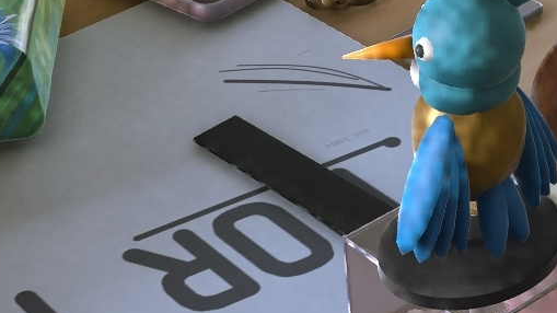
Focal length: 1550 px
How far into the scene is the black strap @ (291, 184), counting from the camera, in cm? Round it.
The black strap @ (291, 184) lies at roughly 70 centimeters from the camera.

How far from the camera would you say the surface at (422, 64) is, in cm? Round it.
The surface at (422, 64) lies at roughly 45 centimeters from the camera.

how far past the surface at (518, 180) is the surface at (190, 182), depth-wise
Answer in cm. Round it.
Along the depth axis, the surface at (190, 182) lies beyond the surface at (518, 180) by 23 centimeters.

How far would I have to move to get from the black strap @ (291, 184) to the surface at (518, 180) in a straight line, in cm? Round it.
A straight line from the black strap @ (291, 184) to the surface at (518, 180) would be 23 centimeters long.

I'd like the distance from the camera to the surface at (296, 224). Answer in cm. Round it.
The camera depth at the surface at (296, 224) is 68 centimeters.

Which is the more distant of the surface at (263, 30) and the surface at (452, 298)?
Of the surface at (263, 30) and the surface at (452, 298), the more remote from the camera is the surface at (263, 30).

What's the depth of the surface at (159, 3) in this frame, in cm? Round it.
The camera depth at the surface at (159, 3) is 86 centimeters.

